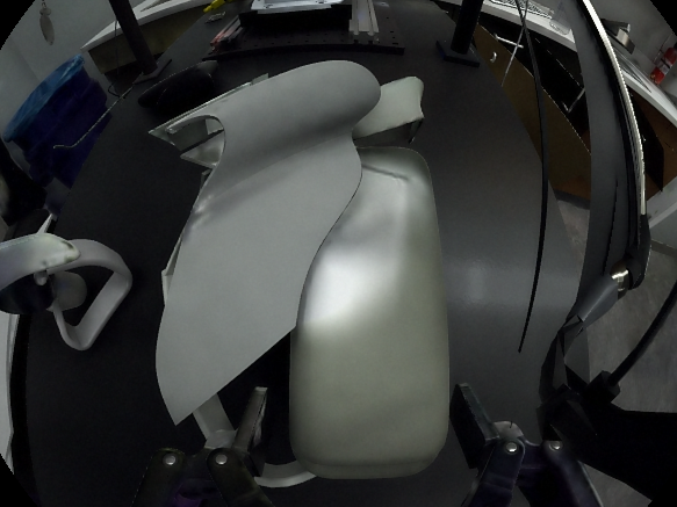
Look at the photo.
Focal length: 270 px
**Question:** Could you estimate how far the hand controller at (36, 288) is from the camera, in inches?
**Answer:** 4.1 in

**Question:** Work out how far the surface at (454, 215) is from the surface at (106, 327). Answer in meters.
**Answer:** 0.310 m

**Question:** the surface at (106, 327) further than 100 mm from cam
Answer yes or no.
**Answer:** yes

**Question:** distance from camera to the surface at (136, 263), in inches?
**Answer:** 7.6 in

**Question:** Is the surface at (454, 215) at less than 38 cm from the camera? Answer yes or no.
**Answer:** yes

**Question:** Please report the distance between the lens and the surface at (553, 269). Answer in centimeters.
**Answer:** 18.5 cm

